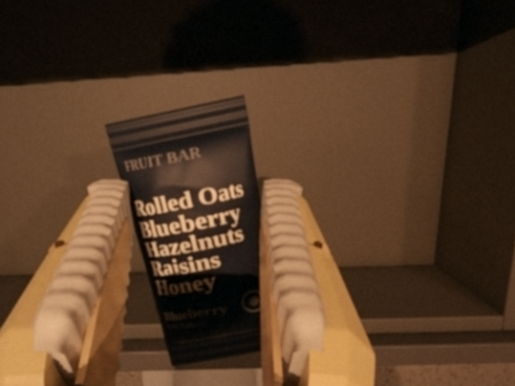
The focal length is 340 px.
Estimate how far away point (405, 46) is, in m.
0.319
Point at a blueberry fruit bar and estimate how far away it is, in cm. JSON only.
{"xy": [160, 152], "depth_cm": 14.9}
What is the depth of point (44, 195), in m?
0.350
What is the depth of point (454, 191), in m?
0.329
